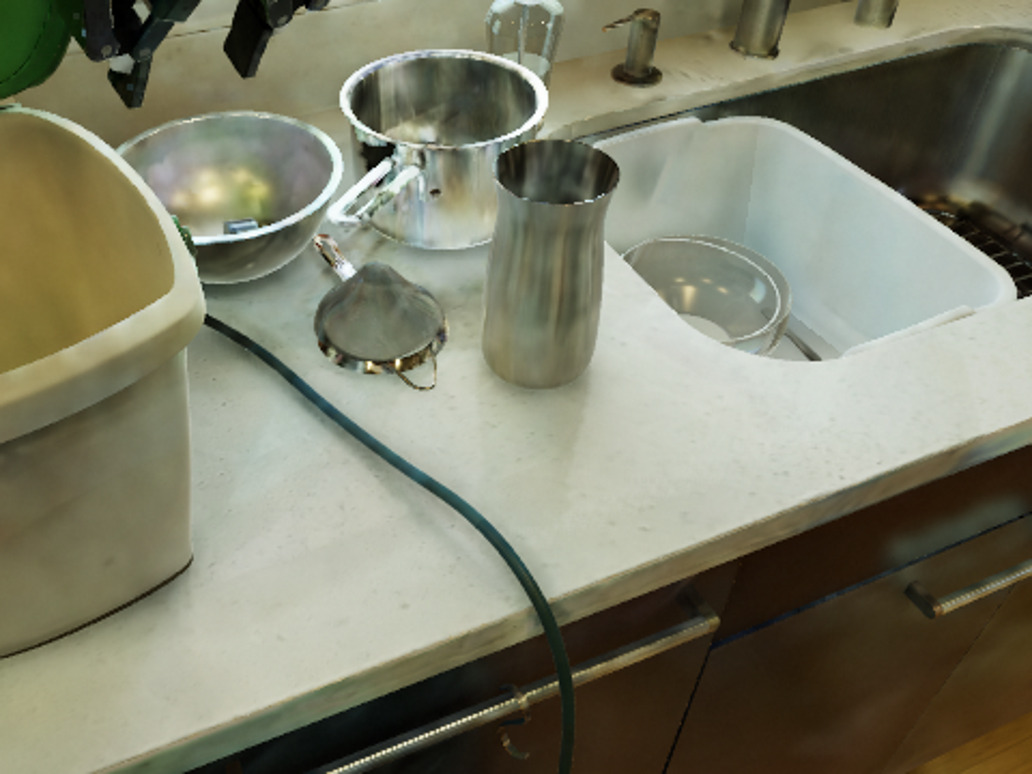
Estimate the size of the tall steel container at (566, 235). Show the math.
True size ≈ 17.3 cm
Edge pixels: (538, 389), (558, 139)
Size in pixels = √((558 − 538)² + (389 − 139)²) = 251 px
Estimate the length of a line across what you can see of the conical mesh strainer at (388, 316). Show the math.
True size ≈ 10.1 cm
Edge pixels: (322, 298), (449, 333)
Size in pixels = √((449 − 322)² + (333 − 298)²) = 132 px
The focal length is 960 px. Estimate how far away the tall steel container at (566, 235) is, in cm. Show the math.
Depth = focal length × true size / size in pixels = 960 × 17.3 / 251 = 66.2 cm
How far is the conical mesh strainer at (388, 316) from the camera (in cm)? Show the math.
Depth = focal length × true size / size in pixels = 960 × 10.1 / 132 = 73.5 cm
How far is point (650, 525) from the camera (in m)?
0.611
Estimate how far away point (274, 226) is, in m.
0.720
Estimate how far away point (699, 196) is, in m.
1.086
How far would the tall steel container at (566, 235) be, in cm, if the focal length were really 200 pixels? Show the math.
Depth = focal length × true size / size in pixels = 200 × 17.3 / 251 = 13.8 cm
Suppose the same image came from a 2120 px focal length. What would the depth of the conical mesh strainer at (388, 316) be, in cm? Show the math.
Depth = focal length × true size / size in pixels = 2120 × 10.1 / 132 = 162.2 cm
